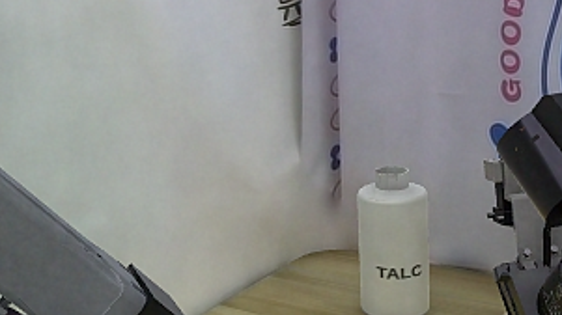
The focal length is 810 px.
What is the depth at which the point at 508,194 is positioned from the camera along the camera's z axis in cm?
59.7

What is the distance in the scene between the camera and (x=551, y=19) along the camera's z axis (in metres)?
0.814

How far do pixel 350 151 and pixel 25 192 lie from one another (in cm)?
56.7

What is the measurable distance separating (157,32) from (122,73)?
61mm

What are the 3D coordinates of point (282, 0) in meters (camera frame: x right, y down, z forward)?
(0.002, -0.181, 0.925)

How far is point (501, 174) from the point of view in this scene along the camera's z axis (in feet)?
1.952

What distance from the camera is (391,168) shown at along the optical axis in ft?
2.684

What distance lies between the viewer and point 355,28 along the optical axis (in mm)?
939

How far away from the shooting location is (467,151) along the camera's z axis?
35.48 inches

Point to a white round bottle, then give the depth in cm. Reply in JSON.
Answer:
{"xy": [402, 274], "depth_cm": 79.3}

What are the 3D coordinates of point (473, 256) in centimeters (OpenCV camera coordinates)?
(21.8, 11.2, 92.6)

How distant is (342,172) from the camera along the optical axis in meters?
0.994

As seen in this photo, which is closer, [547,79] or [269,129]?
[547,79]

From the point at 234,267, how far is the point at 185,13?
0.288m

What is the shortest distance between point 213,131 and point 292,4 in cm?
19.2

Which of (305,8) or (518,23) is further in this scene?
(305,8)

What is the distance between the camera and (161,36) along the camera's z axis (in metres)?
0.765
